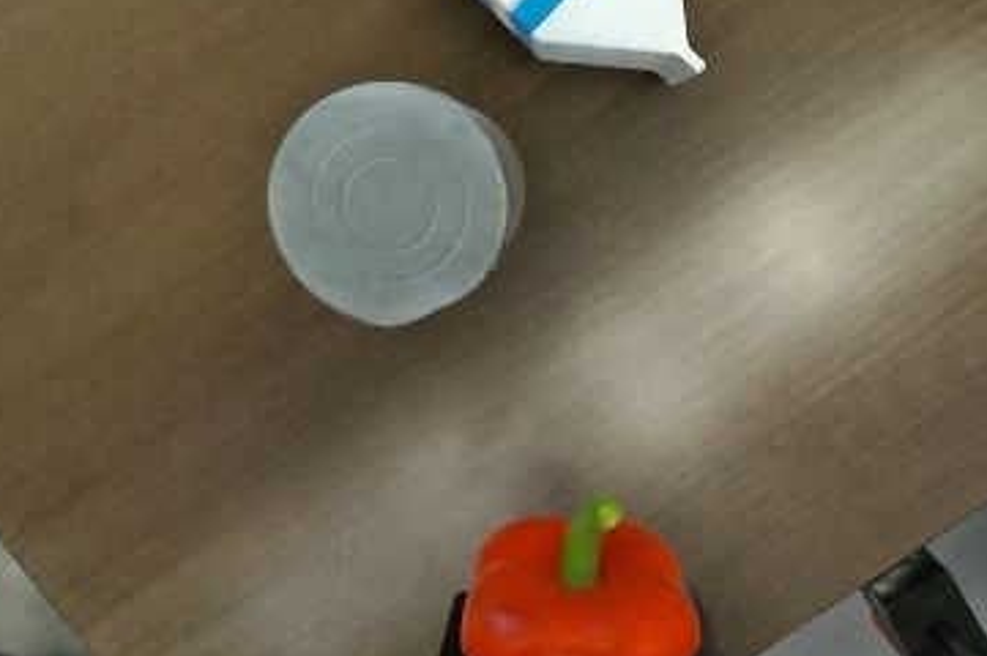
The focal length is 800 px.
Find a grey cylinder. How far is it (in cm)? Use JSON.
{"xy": [364, 173], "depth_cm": 14.0}
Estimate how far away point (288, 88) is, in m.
0.199
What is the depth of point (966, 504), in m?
0.212
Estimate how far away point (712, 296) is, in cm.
20.6
